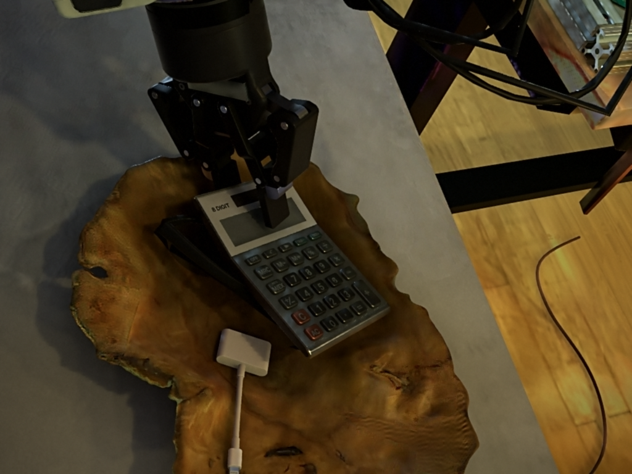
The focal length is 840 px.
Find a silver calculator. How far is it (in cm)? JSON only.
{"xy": [330, 304], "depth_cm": 59.6}
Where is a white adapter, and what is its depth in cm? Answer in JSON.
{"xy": [239, 356], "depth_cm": 59.3}
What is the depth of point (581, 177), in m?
1.755
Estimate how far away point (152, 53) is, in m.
0.745
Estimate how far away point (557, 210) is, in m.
1.857
